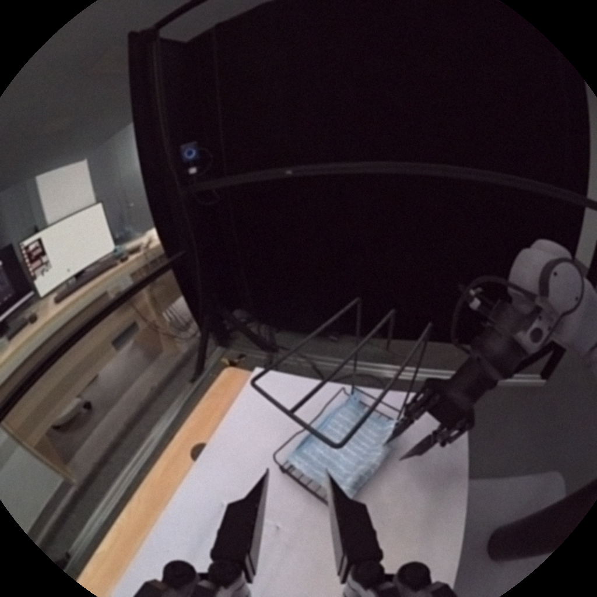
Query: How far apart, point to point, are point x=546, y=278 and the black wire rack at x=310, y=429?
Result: around 26.0 centimeters
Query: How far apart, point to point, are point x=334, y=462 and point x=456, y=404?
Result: around 20.2 centimeters
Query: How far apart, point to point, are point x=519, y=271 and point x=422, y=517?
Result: around 37.9 centimeters
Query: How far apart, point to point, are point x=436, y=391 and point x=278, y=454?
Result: around 30.2 centimeters
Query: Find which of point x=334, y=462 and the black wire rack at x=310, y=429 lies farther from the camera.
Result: point x=334, y=462
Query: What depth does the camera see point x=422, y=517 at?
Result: around 24.6 centimeters
